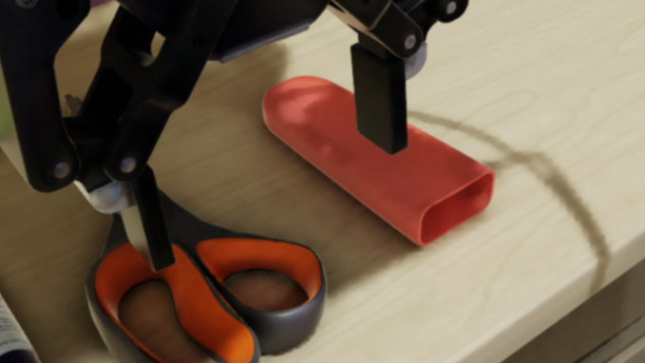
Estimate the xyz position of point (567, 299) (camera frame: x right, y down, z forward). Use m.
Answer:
(0.091, 0.044, 0.311)

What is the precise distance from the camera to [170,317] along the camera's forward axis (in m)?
0.29

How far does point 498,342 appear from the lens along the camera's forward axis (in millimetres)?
291

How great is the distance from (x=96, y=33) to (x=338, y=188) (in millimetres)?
192

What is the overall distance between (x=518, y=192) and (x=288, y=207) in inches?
3.74

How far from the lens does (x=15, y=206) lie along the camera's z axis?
34.6cm

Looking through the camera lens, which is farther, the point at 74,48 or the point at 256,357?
the point at 74,48

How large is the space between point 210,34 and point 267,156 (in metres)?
0.15

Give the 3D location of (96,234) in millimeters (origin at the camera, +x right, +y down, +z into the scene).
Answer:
(-89, 21, 331)

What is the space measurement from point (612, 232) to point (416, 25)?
0.12 m

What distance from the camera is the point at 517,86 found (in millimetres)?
407

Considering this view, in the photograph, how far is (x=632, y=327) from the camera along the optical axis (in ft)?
1.99

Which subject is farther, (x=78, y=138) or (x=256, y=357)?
(x=256, y=357)

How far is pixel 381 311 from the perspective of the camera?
29.5cm

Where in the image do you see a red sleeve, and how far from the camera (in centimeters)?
(425, 170), 32.4 centimeters

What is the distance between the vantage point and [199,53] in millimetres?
220

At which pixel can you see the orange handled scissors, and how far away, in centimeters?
[124,270], 30.4 centimeters

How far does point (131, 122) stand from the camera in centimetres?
22.3

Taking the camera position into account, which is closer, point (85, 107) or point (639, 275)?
point (85, 107)
